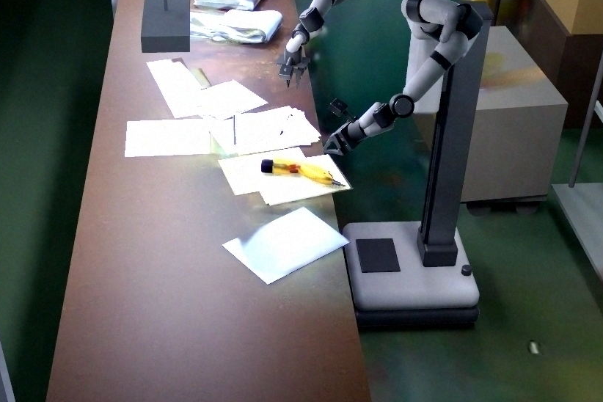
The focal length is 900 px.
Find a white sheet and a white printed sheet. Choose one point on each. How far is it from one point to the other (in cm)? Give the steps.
White sheet: at (142, 144), depth ≈ 289.9 cm
White printed sheet: at (267, 128), depth ≈ 298.7 cm
Difference across the image ≈ 40.5 cm
Depth difference = 298.7 - 289.9 = 8.8 cm
Distance = √(difference across the image² + depth difference²) = √(40.5² + 8.8²) = 41.4 cm
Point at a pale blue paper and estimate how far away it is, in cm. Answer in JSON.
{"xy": [293, 239], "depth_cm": 253.5}
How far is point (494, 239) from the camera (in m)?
3.909
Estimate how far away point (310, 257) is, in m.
2.474
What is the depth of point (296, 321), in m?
2.278
